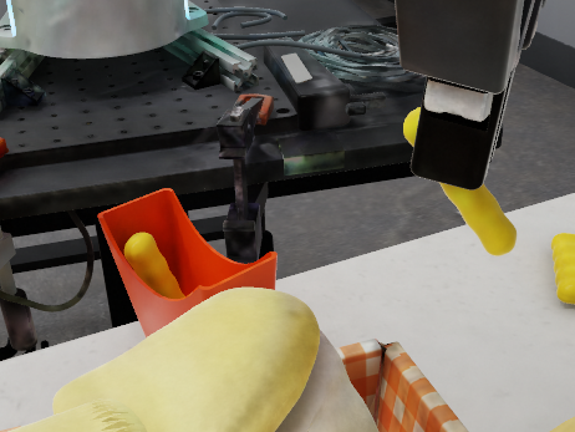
the yellow toy fry near [500, 240] range from camera: 26.5 cm
depth to the point at [371, 127]: 69.6 cm
depth at the point at [143, 387]: 14.9 cm
camera-nearest of the point at [361, 233] and the point at [304, 362]: the point at [304, 362]
